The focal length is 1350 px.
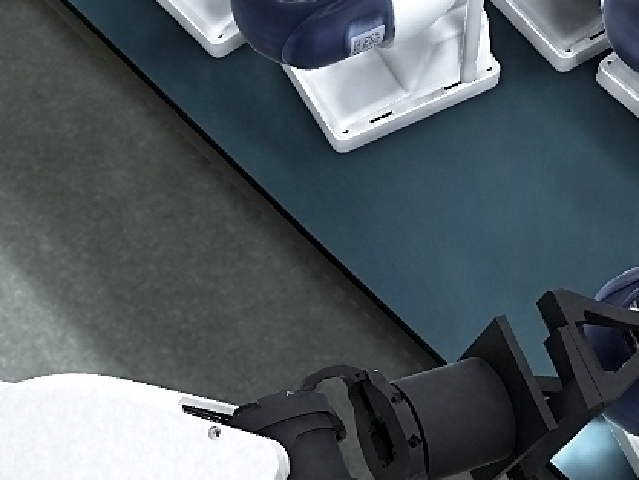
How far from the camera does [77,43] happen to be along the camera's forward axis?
82.04 inches

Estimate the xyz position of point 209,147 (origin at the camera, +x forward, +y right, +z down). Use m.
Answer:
(1.043, -0.085, -0.071)

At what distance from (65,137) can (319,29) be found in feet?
3.825

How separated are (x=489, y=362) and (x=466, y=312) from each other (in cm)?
22.9

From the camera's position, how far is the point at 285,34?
2.951ft

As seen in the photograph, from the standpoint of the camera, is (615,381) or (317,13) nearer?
(615,381)

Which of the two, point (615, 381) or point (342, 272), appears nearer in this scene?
point (615, 381)

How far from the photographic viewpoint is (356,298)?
99.1 centimetres

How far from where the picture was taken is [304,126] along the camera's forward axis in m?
1.041

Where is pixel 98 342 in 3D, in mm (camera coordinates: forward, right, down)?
(1831, -298, 138)

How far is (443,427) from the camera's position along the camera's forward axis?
2.310 feet

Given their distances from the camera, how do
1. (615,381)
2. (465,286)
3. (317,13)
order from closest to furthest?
(615,381), (317,13), (465,286)

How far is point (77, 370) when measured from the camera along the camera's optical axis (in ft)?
5.942

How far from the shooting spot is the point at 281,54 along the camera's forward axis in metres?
0.917

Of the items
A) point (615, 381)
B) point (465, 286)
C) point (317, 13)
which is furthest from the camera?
point (465, 286)

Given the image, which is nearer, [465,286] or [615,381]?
[615,381]

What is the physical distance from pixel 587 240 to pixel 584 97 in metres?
0.128

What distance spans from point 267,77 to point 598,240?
11.29 inches

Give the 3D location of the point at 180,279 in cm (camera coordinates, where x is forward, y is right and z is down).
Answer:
(187.6, -19.3, 5.5)

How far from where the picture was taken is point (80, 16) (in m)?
1.099

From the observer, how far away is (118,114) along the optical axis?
6.615ft

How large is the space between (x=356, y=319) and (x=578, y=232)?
869 mm
